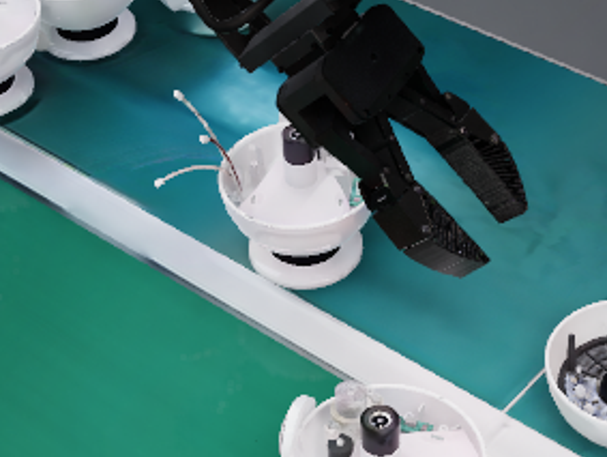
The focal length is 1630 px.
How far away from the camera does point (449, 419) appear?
1.036 m

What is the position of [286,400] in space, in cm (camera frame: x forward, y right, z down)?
(114.5, -1.2, 12.0)

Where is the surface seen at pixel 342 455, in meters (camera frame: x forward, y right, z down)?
(1.010, 0.024, 0.141)

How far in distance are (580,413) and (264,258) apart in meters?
0.284

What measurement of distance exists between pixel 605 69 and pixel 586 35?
0.095m

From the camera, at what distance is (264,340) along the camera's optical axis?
118.8cm

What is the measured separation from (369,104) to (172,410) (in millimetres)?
291

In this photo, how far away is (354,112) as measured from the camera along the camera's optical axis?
0.975 metres

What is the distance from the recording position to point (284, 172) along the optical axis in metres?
1.202

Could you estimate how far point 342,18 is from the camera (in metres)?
0.990

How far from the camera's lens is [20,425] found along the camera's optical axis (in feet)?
3.737

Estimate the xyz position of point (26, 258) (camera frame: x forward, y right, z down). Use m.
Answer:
(1.268, -0.216, 0.023)

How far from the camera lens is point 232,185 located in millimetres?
1225

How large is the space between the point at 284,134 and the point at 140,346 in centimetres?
18.8

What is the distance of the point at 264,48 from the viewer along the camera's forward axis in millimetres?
1009

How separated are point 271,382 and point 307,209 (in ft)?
0.422

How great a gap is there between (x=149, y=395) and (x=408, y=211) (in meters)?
0.272

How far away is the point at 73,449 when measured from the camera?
1.121 m
